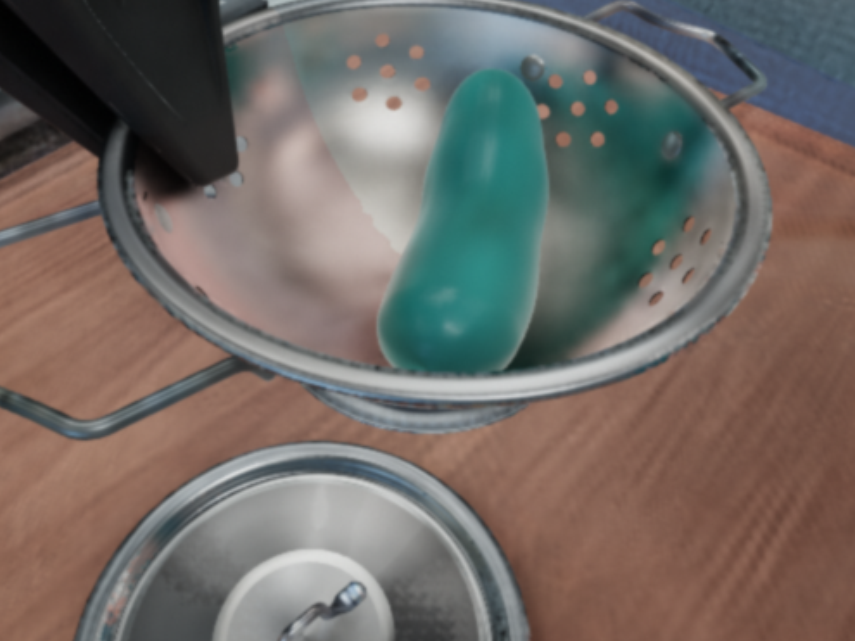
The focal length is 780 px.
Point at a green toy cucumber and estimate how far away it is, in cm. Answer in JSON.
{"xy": [486, 313], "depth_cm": 10.3}
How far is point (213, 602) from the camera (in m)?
0.176
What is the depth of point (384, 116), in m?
0.159
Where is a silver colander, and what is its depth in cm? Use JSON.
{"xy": [330, 196], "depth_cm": 15.2}
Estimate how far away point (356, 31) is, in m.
0.153
